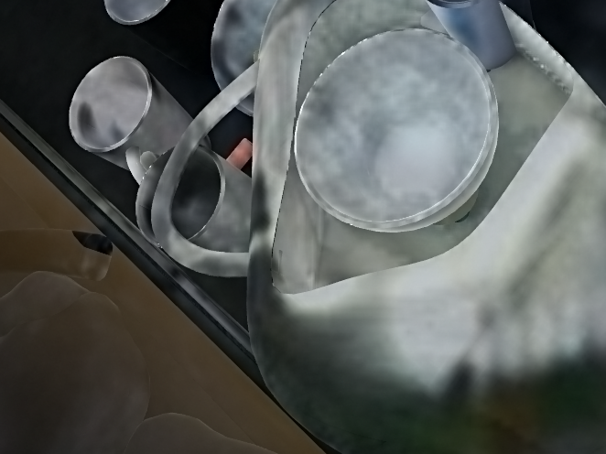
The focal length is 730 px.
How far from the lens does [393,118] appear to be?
0.48 m

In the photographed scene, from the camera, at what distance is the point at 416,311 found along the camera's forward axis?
393mm

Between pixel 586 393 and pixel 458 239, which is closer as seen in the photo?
pixel 586 393

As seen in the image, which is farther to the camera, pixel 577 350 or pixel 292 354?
pixel 292 354

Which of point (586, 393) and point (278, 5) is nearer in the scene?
point (586, 393)

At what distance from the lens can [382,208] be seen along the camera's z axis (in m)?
0.46

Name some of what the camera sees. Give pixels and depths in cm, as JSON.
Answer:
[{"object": "small bowl", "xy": [384, 132], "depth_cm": 48.1}]

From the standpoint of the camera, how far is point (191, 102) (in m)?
0.79

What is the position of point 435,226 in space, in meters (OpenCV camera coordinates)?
(0.098, 0.000, 0.537)

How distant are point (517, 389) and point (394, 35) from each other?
0.704 ft

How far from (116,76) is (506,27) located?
0.39m

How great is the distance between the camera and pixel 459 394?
0.38 m

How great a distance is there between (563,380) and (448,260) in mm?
85

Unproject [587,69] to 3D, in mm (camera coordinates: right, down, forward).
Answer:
(236, -130, 608)

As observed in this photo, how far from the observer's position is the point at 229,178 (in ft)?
1.85

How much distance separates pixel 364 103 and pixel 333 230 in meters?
0.09

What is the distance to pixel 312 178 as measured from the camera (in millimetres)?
442

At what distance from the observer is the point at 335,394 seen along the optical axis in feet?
1.37
